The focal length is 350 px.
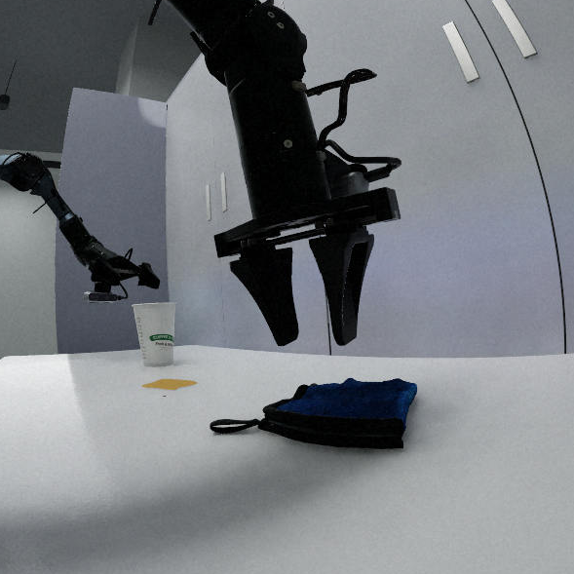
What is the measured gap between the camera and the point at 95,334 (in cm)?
110.5

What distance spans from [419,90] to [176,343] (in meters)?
1.145

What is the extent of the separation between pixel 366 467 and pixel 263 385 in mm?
250

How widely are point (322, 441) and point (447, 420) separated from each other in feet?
0.297

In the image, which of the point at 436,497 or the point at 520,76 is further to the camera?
the point at 520,76

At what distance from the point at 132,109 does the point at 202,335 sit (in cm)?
102.5

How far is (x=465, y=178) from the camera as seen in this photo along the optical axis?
1.408ft

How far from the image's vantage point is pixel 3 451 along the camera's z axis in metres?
0.155

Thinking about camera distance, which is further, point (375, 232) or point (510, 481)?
point (375, 232)

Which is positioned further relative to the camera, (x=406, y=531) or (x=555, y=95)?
(x=555, y=95)

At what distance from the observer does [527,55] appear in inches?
12.47

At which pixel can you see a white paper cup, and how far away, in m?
(158, 331), 0.588 m

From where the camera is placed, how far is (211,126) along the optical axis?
1.016 metres

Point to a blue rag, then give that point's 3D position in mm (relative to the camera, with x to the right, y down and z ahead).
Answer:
(380,407), at (63, 79, 214)

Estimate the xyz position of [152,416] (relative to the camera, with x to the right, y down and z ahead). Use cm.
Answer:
(-11.6, 11.6, 27.4)

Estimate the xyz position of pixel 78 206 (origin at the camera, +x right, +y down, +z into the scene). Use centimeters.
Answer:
(-77.1, -29.9, 109.9)

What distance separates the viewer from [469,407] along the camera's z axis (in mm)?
226

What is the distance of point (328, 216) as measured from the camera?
216mm

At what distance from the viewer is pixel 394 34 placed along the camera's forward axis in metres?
0.483
